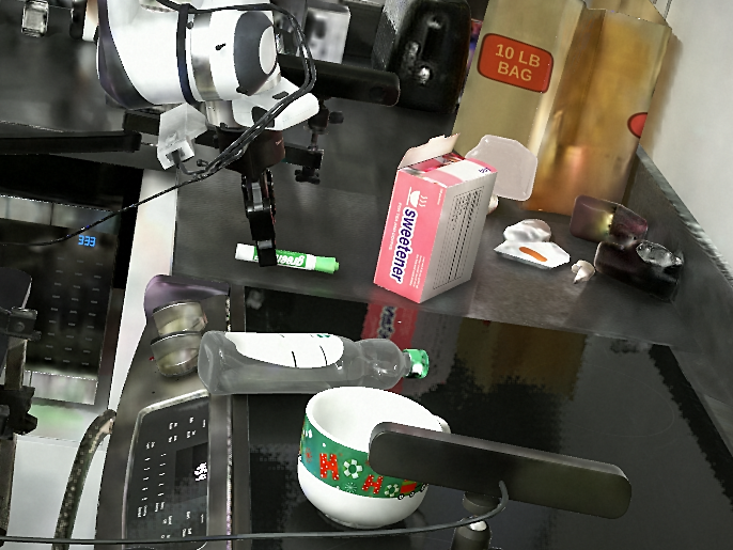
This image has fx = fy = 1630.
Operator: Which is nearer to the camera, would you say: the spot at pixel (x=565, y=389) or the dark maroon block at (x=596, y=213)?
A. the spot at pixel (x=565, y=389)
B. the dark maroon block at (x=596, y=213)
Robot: A.
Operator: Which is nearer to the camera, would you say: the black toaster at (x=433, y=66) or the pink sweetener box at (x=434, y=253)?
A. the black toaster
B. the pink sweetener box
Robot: B.
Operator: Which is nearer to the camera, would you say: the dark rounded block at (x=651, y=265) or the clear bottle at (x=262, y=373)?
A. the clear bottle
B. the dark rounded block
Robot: A.
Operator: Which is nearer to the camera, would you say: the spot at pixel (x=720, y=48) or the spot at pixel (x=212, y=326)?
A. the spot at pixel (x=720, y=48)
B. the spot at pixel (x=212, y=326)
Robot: B.
